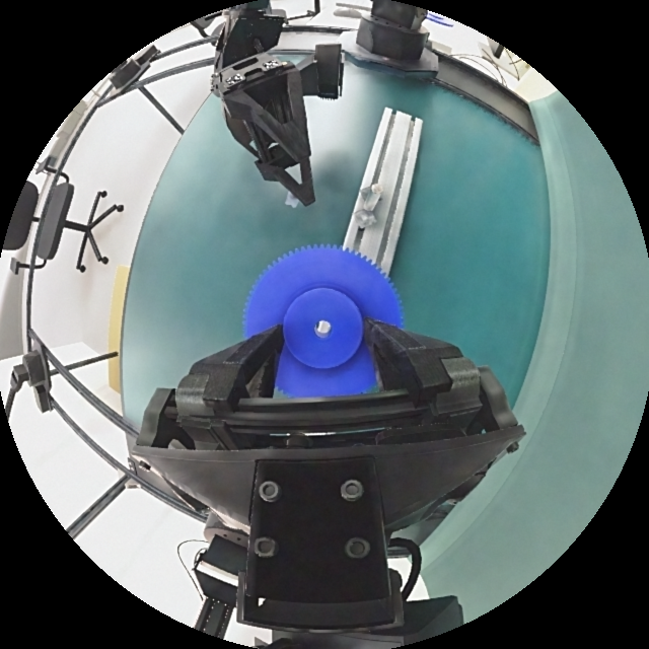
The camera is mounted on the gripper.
If I drew a straight line from the spot at (303, 194) to the spot at (508, 498), how long would it be (centimetres)?

I get 53.3 cm.

If I drew a straight line from the spot at (293, 271) to the spot at (211, 423), how long would it be (centimetres)?

I get 11.8 cm.

If I drew a straight line from the spot at (568, 346) to the spot at (412, 231), how long would it be (centimetres)?

I get 31.0 cm.

Quick one: the spot at (293, 271) nearer the lens than the spot at (211, 423)? Answer yes or no.

no

Which of these two is further from the camera: the spot at (412, 231), the spot at (412, 432)?

the spot at (412, 231)

